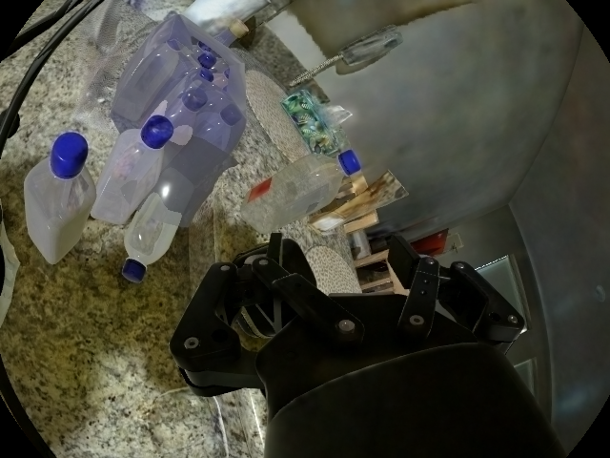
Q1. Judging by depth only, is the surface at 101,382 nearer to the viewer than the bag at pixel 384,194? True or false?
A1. True

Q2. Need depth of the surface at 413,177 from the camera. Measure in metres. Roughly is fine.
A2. Depth: 1.70 m.

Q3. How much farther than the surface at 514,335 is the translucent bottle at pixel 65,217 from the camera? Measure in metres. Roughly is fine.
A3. Just about 0.06 m.

